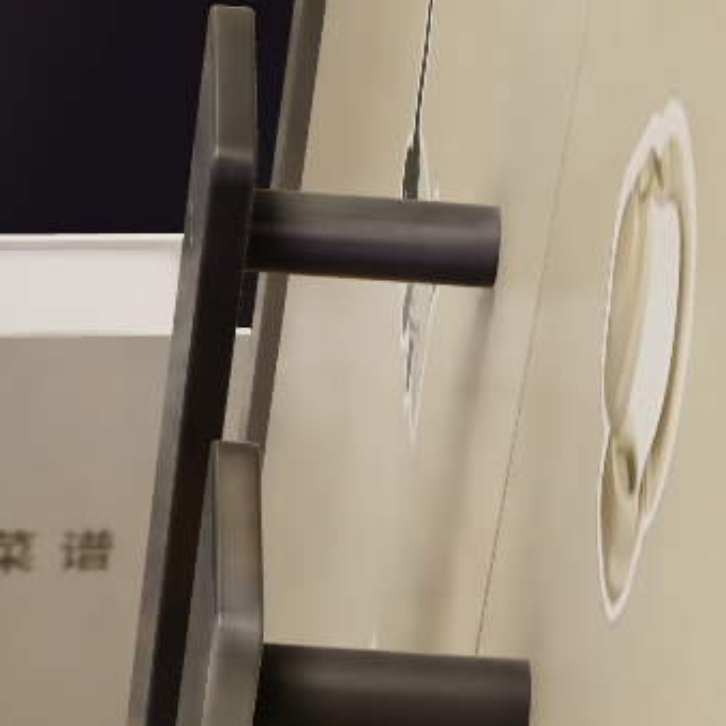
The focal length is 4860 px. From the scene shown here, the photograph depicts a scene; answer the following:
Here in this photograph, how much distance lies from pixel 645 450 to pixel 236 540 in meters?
0.065

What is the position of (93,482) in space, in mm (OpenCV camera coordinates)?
(-59, 26, 1070)

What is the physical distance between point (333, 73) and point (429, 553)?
7.71 inches

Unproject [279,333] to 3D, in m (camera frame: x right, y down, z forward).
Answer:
(-0.015, -0.005, 0.863)

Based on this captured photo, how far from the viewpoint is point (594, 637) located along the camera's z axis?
0.462 metres

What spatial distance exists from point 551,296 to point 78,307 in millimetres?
552

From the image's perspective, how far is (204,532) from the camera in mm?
503

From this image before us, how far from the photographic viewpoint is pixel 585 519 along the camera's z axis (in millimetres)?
473

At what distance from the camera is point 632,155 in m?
0.458

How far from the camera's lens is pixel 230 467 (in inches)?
19.60

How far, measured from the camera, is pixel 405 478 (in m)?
0.640

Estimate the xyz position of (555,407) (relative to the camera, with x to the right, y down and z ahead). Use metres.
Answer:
(0.020, 0.005, 0.499)

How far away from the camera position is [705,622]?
400mm

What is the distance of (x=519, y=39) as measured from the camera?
0.553 meters

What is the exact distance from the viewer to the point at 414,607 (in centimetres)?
62.0

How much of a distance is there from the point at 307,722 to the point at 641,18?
89mm
